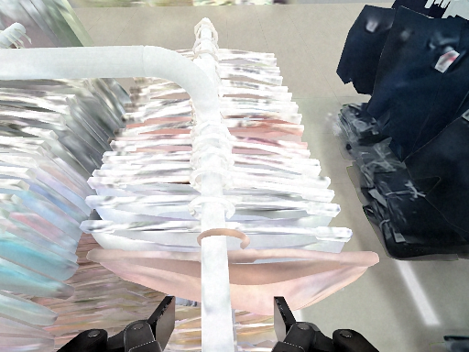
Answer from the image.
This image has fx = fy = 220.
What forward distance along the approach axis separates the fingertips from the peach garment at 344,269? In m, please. Approximately 0.056 metres
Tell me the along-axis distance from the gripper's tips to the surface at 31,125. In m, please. Approximately 0.175 metres
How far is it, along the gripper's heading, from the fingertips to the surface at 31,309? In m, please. Approximately 0.106 metres
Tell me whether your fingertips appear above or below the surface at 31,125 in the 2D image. Below
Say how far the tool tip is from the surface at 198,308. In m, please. Approximately 0.404 metres
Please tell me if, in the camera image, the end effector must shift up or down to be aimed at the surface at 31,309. Down
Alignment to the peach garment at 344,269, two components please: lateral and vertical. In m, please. Right 0.116 metres and up 0.010 metres
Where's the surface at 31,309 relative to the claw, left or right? Left
